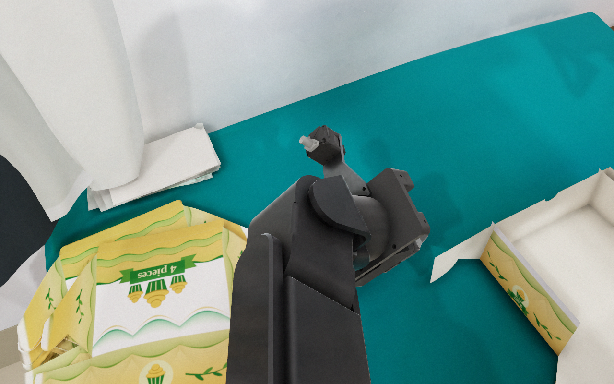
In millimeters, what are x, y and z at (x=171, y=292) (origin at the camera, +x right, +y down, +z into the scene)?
(-139, 102, 593)

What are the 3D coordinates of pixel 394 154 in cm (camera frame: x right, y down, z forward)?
(10.7, -4.5, 70.9)

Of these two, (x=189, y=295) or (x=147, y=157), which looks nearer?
(x=189, y=295)

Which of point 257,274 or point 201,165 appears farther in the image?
point 201,165

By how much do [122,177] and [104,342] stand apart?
0.20 metres

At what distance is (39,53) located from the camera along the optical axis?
529mm

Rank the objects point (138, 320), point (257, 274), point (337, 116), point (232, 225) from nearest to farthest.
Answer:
point (257, 274) → point (138, 320) → point (232, 225) → point (337, 116)

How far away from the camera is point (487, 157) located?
688 mm

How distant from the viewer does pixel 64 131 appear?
60.5 centimetres

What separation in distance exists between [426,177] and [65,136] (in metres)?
0.40

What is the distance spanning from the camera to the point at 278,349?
31.4 centimetres

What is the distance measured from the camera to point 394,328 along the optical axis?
0.57 metres

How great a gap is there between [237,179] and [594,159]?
0.42m

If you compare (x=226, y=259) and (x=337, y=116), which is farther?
(x=337, y=116)

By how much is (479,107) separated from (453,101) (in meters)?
0.03

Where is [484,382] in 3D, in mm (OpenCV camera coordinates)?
(162, 173, 529)

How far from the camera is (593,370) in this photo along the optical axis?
520 millimetres

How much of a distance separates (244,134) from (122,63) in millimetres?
217

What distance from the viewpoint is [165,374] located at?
0.54m

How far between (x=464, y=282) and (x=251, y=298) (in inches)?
12.07

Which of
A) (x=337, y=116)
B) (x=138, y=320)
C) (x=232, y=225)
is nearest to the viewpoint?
(x=138, y=320)

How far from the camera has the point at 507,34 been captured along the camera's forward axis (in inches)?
32.25

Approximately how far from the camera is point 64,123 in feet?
1.96
